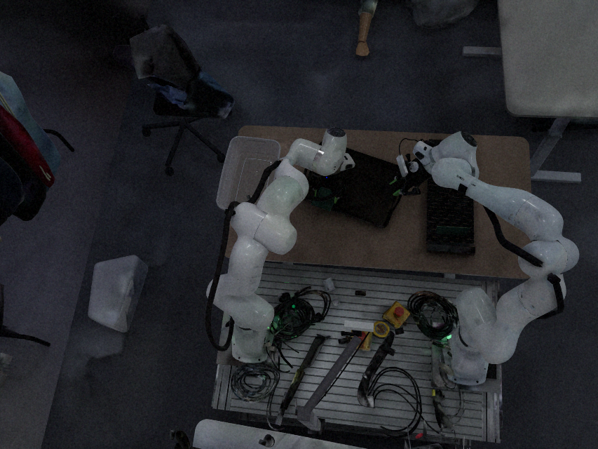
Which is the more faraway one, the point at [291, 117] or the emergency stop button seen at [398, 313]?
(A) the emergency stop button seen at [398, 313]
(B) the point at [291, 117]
B
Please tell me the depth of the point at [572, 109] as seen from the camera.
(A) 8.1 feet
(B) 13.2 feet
A
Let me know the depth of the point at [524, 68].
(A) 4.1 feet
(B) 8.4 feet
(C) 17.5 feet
B
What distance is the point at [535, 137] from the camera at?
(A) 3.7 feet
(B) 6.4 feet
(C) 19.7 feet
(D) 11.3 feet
D
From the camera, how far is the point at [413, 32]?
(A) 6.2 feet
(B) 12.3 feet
B
